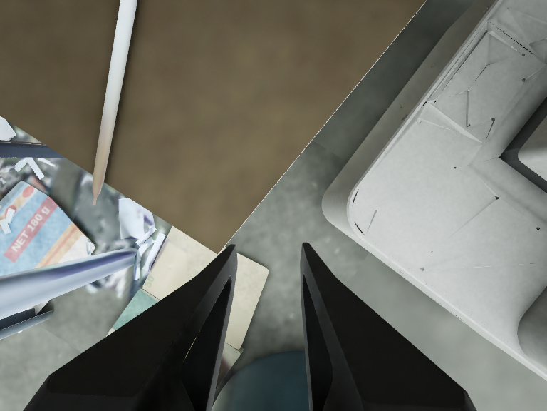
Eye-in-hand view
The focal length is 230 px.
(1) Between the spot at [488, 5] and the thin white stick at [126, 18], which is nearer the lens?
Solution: the thin white stick at [126, 18]
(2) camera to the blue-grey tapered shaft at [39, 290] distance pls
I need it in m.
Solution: 0.37m
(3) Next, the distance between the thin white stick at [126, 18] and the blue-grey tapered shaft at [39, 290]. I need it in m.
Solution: 0.42m
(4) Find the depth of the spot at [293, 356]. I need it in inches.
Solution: 22in
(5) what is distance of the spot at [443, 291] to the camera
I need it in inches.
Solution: 12in
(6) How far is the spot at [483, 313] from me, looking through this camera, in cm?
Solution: 31cm
